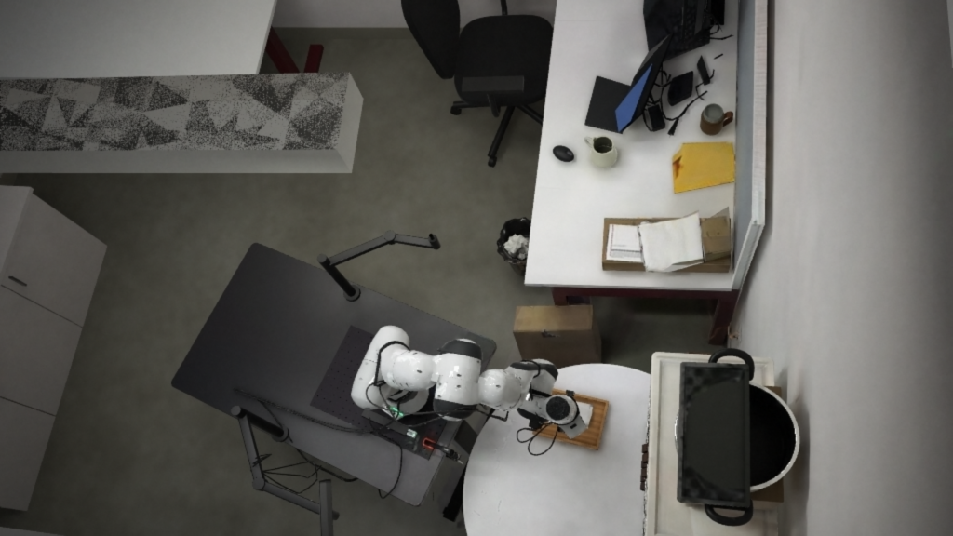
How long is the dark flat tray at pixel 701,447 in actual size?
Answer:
0.30 m.
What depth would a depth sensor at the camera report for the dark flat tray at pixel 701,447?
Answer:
1.81 m.
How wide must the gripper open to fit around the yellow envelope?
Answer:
0.23 m.
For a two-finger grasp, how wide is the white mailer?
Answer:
0.21 m.
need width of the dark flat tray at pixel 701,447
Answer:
0.15 m.
